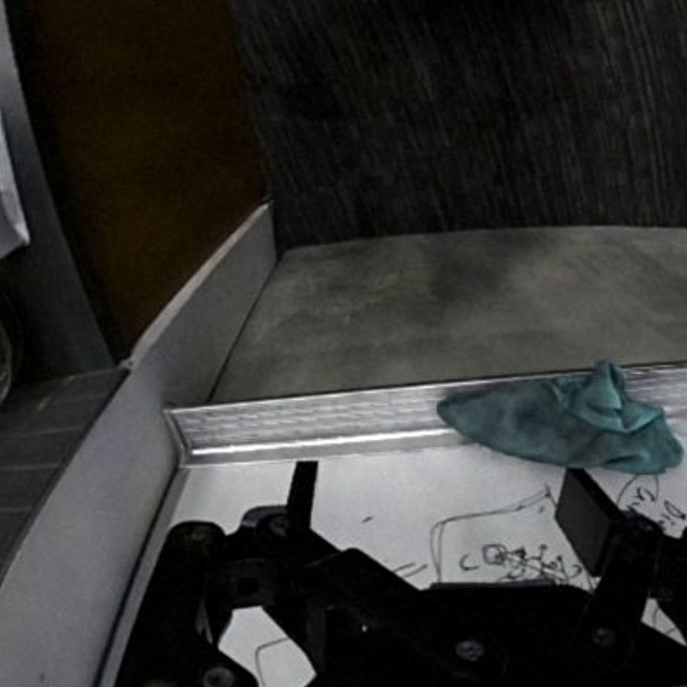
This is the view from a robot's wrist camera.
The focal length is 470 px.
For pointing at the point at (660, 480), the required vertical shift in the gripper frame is down.
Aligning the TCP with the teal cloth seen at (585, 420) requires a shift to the right.
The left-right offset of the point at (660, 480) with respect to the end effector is 27.7 cm to the right.
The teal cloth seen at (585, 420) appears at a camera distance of 40.0 cm.
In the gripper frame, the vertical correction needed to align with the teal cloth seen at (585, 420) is 5.9 cm down.
